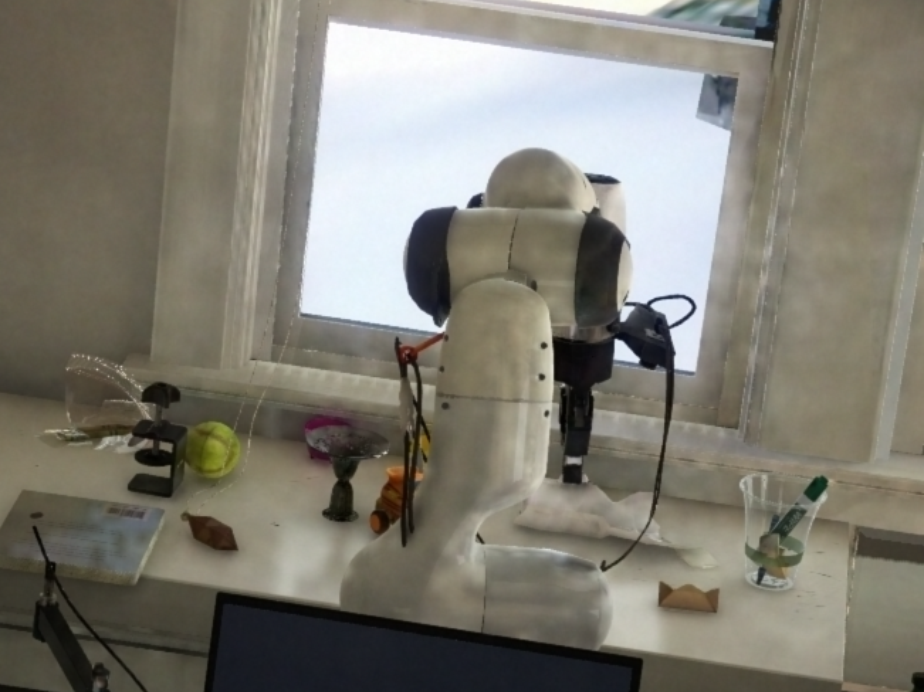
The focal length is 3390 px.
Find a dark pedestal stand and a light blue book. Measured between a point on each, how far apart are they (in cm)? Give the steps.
Dark pedestal stand: at (338, 502), depth: about 373.9 cm
Light blue book: at (81, 540), depth: about 358.1 cm
Gap across the image: about 27.2 cm
Depth gap = 373.9 - 358.1 = 15.8 cm
Total distance = sqrt(gap across the image^2 + depth gap^2) = sqrt(27.2^2 + 15.8^2) = 31.5 cm
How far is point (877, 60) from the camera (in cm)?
371.0
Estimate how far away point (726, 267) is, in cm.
386.9
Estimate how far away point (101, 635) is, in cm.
361.4
